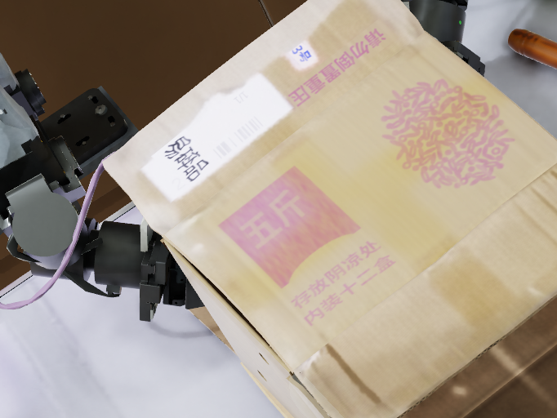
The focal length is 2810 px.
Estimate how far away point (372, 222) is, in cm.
231.5
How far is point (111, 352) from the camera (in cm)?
256.8
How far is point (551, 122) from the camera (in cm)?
259.7
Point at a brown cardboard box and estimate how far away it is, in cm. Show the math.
Position in the image: (383, 285)
Opposite edges: (254, 380), (551, 134)
Size in pixels = √((551 − 254)² + (380 − 134)²) = 386 px
True size ≈ 34.2 cm
Distance from the camera = focal length × true size / size in pixels = 2810 × 34.2 / 386 = 249.0 cm
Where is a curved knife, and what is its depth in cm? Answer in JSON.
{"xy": [537, 51], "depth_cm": 262.9}
